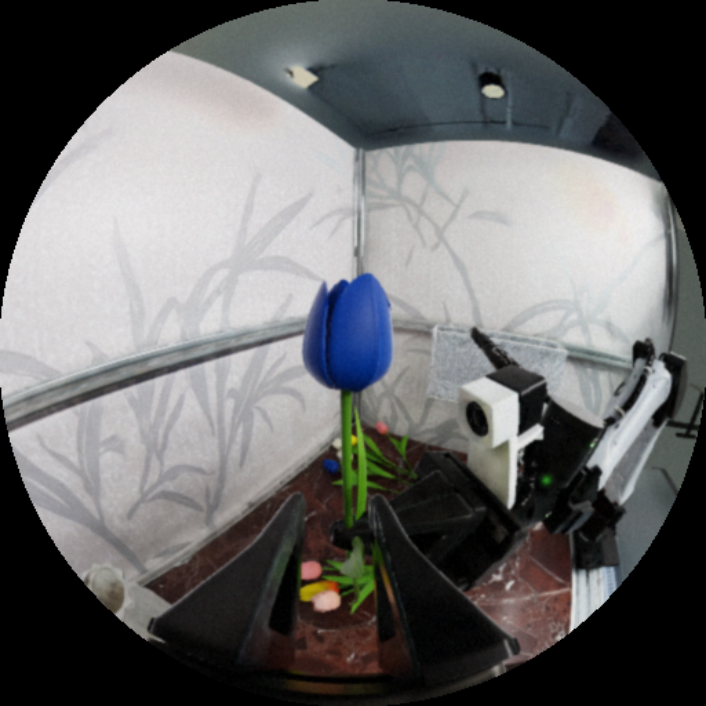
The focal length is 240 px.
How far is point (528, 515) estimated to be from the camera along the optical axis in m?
0.131

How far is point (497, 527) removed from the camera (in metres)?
0.101

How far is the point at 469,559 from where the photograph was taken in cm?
10.0

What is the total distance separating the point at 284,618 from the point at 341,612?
0.371 metres

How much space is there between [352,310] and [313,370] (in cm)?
2.4

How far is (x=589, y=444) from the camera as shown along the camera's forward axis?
111mm

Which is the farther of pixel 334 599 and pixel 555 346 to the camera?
pixel 555 346

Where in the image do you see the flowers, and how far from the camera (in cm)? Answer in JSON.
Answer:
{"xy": [327, 599], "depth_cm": 21.2}

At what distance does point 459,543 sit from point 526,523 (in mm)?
73

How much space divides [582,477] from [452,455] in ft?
0.447

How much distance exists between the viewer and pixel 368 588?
24.9cm

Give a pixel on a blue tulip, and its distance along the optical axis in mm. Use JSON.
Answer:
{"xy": [352, 327], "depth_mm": 78}

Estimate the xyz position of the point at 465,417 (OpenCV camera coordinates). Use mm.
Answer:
(63, 36, 125)

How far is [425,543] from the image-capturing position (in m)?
0.117

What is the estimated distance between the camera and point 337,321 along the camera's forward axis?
0.254ft

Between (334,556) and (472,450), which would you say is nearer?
(472,450)

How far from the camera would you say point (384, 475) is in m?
0.562

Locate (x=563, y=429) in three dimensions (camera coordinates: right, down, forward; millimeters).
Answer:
(155, 56, 126)

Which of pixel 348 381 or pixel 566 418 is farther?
pixel 566 418
